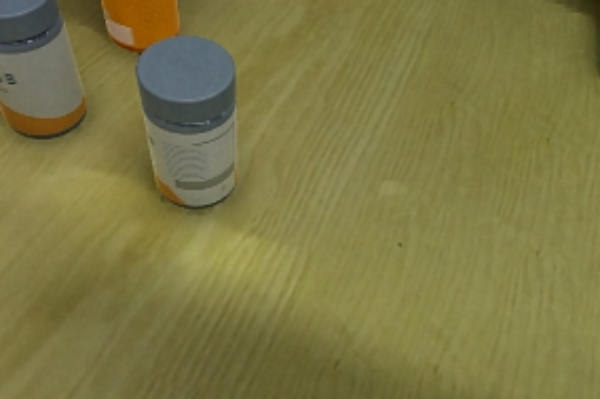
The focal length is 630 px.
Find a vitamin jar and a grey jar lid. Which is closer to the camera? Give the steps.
Vitamin jar: pixel (41, 62), depth ≈ 35.7 cm
Grey jar lid: pixel (184, 77), depth ≈ 32.0 cm
Compare the depths: 32.0 < 35.7
Closer: grey jar lid
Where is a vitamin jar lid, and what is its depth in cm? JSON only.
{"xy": [17, 5], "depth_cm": 33.2}
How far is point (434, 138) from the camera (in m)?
0.452
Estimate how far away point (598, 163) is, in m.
0.460
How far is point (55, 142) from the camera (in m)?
0.405
